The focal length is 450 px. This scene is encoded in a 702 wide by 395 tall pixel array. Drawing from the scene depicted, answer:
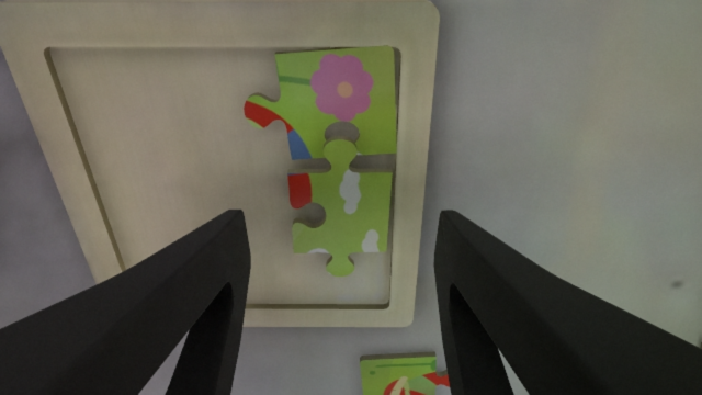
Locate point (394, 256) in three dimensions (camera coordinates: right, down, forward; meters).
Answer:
(0.014, 0.019, 0.142)

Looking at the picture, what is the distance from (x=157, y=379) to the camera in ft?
0.599

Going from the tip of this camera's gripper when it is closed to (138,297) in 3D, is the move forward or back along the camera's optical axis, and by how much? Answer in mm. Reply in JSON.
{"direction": "back", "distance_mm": 43}

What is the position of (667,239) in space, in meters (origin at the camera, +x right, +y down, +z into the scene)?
(0.102, 0.014, 0.145)

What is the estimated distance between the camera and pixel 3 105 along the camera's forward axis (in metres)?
0.123

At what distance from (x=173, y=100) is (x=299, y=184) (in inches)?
1.57

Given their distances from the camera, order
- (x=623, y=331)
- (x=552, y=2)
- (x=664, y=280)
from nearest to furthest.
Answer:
1. (x=623, y=331)
2. (x=552, y=2)
3. (x=664, y=280)

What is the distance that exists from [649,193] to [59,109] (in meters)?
0.169

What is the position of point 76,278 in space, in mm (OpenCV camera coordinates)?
(-95, 28, 155)

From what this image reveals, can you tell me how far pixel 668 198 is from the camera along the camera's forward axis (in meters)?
0.137

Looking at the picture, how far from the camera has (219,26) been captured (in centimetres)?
10.7

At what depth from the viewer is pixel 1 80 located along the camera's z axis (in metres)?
0.119

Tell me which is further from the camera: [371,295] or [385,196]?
[371,295]

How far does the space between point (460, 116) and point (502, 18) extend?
0.027 m

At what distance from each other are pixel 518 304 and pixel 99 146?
120 mm

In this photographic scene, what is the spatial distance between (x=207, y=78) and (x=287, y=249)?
0.058 metres

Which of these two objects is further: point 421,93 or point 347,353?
point 347,353

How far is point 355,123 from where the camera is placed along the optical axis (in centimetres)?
11.9

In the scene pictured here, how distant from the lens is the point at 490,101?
122mm

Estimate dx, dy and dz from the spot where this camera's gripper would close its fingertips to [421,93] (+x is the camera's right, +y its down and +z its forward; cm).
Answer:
(2.0, -3.4, 2.2)

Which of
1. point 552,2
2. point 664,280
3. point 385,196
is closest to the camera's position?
point 552,2

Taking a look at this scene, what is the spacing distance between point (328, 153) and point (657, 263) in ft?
0.386

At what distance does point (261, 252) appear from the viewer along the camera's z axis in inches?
5.71

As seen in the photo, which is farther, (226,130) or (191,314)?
(226,130)

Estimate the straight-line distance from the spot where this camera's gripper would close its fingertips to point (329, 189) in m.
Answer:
0.037

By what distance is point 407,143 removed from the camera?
0.122m

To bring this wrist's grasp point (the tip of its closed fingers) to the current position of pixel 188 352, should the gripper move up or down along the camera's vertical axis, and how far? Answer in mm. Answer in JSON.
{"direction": "down", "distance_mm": 19}
